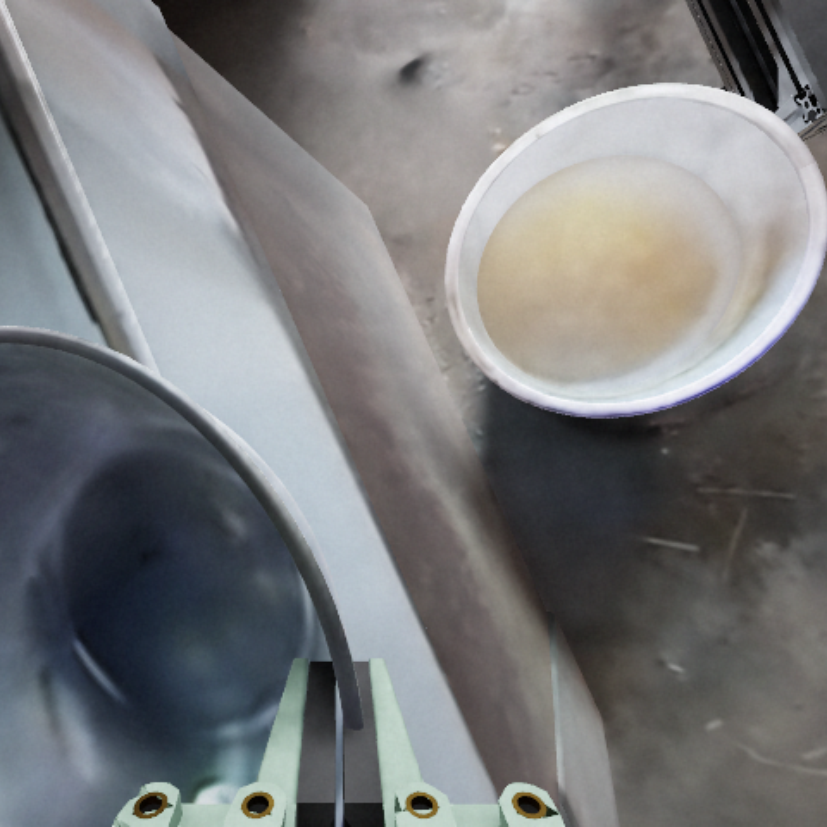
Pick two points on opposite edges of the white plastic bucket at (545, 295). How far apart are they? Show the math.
Actual size ≈ 30.1 cm
Edge pixels: (566, 108), (707, 392)
Size in pixels = √((707 - 566)² + (392 - 108)²) = 317 px
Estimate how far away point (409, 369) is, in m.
0.713
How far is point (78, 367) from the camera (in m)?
0.178
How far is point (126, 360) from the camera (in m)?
0.139
